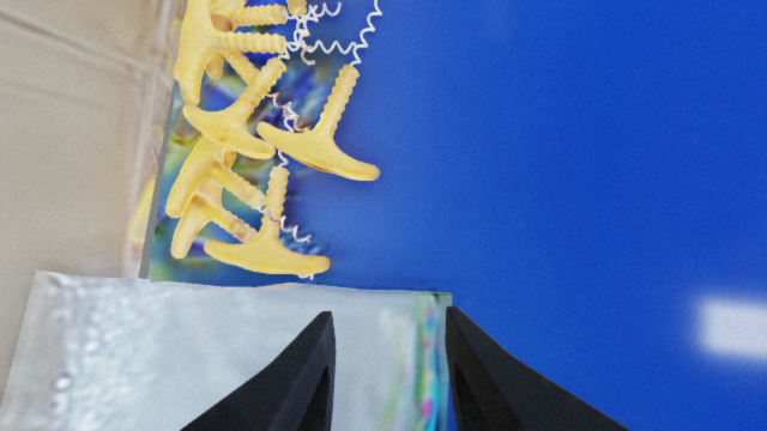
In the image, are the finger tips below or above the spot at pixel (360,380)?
Above.
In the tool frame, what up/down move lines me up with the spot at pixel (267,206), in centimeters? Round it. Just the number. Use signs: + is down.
2
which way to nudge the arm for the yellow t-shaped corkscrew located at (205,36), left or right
left
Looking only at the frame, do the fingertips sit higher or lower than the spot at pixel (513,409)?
Higher.
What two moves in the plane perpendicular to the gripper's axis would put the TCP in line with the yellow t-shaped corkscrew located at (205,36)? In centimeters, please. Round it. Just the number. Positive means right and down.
(-11, -7)
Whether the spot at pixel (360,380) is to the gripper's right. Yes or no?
No.
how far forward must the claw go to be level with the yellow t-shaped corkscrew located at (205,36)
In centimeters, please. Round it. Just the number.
17
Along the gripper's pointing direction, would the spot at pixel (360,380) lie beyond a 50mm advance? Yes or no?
Yes.
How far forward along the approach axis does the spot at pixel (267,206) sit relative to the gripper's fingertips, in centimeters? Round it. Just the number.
13
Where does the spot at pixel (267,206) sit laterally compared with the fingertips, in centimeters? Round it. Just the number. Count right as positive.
-7
